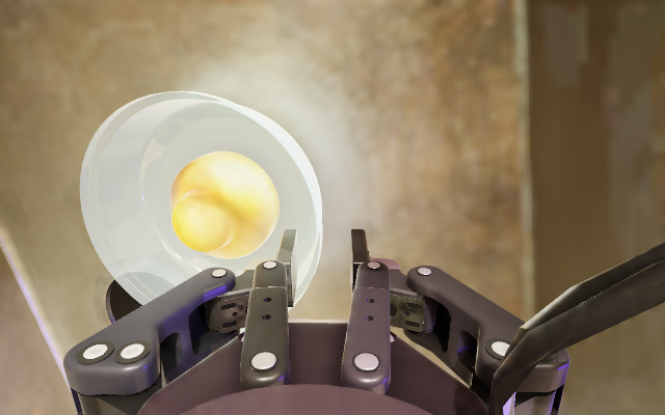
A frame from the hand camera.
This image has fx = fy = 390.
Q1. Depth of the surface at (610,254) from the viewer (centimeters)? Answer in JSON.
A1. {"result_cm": 12.7}

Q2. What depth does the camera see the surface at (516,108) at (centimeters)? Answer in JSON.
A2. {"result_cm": 21.0}

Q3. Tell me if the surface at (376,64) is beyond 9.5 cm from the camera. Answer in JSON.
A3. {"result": true}

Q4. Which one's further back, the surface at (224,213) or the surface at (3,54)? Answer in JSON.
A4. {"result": "surface at (3,54)"}

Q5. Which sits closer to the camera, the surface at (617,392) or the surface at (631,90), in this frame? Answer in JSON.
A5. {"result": "surface at (631,90)"}

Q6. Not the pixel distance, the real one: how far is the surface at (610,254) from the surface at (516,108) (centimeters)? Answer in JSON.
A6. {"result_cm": 10.8}

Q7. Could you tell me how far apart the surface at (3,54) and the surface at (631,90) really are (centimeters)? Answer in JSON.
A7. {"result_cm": 34.4}

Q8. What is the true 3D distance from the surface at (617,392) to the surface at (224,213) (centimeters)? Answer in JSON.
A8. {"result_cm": 18.9}

